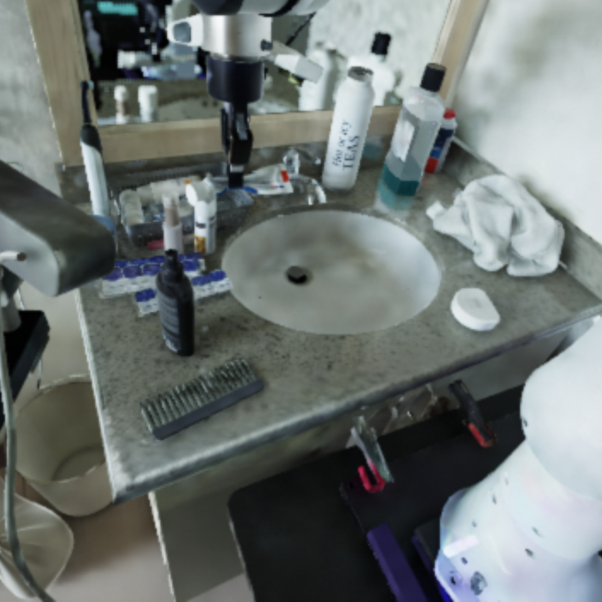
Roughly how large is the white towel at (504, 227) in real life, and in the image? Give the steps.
Actual size ≈ 22.9 cm
Opposite edges: (462, 192), (554, 270)
Size in the image = √((554 - 462)² + (270 - 192)²) = 121 px
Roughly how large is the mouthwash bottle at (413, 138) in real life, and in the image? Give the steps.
Actual size ≈ 22.0 cm
Opposite edges: (397, 194), (428, 90)
Size in the image = √((428 - 397)² + (194 - 90)²) = 109 px
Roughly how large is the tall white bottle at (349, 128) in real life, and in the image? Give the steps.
Actual size ≈ 25.1 cm
Opposite edges: (338, 192), (361, 66)
Size in the image = √((361 - 338)² + (192 - 66)²) = 128 px
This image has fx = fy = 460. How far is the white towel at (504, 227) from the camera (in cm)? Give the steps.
Distance = focal length × actual size / size in the image = 460 × 22.9 / 121 = 87.1 cm
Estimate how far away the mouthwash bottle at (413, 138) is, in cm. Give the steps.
Distance = focal length × actual size / size in the image = 460 × 22.0 / 109 = 92.8 cm
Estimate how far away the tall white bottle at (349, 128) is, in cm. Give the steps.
Distance = focal length × actual size / size in the image = 460 × 25.1 / 128 = 90.2 cm
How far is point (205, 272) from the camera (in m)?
0.77
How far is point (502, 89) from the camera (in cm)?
99.2
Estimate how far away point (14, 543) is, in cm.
21.7
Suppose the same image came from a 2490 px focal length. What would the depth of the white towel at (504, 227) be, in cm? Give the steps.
Distance = focal length × actual size / size in the image = 2490 × 22.9 / 121 = 471.2 cm
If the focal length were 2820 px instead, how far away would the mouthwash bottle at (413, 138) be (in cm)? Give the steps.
Distance = focal length × actual size / size in the image = 2820 × 22.0 / 109 = 569.2 cm
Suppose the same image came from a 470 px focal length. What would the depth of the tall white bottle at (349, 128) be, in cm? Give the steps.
Distance = focal length × actual size / size in the image = 470 × 25.1 / 128 = 92.2 cm
